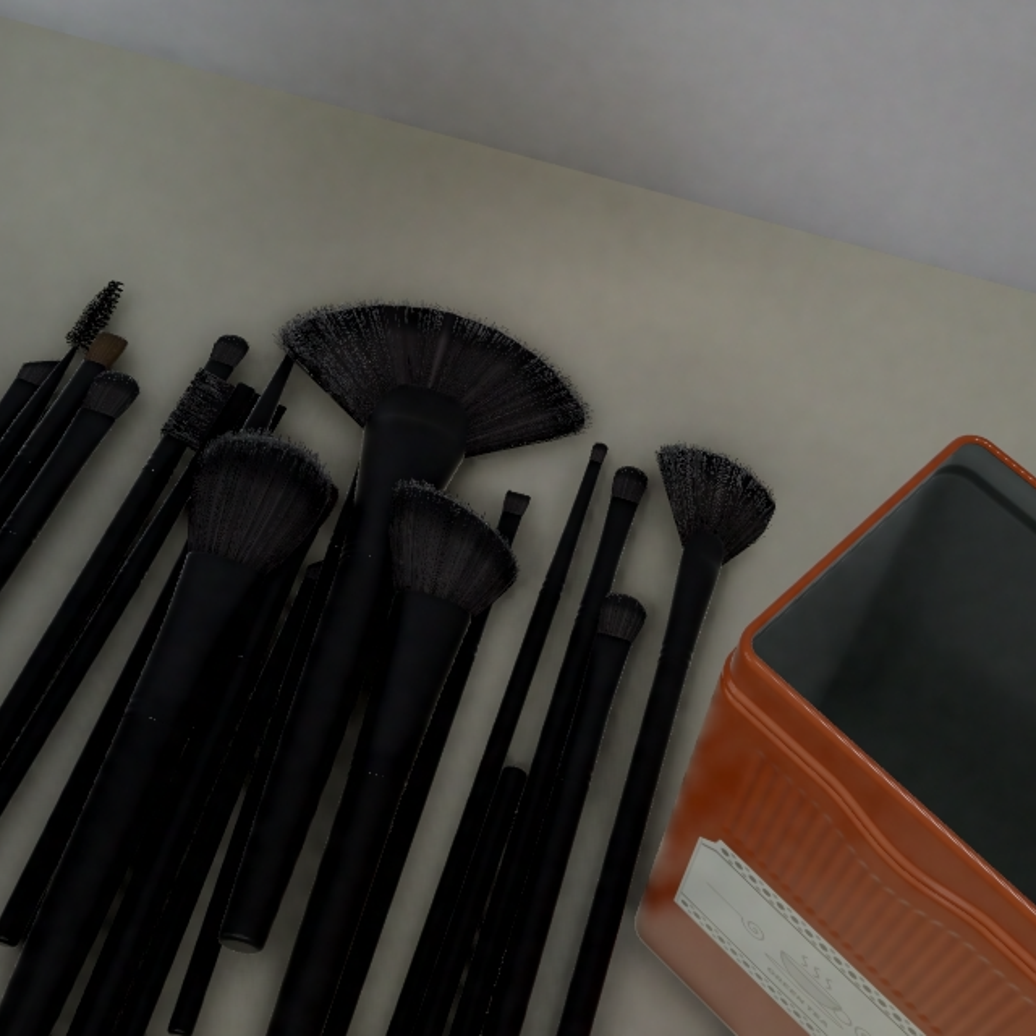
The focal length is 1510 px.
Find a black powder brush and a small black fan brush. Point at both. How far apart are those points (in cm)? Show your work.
Black powder brush: at (229, 513), depth ≈ 37.1 cm
Small black fan brush: at (713, 520), depth ≈ 40.5 cm
Gap across the image ≈ 11.9 cm
Depth gap = 40.5 − 37.1 = 3.4 cm
Straight-line distance = √(gap across the image² + depth gap²) = √(11.9² + 3.4²) = 12.4 cm
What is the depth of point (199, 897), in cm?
33.8
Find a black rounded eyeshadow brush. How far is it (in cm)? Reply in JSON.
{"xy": [73, 458], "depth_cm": 38.5}
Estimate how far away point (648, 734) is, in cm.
36.7
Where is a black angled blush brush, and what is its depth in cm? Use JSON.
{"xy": [455, 557], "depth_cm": 37.3}
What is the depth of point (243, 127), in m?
0.464
